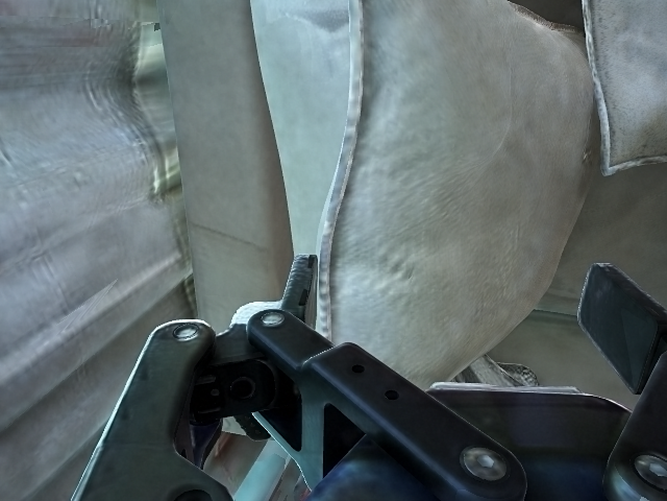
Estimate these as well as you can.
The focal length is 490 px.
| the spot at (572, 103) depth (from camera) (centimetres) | 44.7 |
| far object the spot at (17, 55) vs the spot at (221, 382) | spot at (17, 55) |
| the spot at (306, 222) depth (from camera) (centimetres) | 48.9 |
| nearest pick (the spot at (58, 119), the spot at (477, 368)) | spot at (58, 119) |
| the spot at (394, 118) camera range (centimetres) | 27.2 |
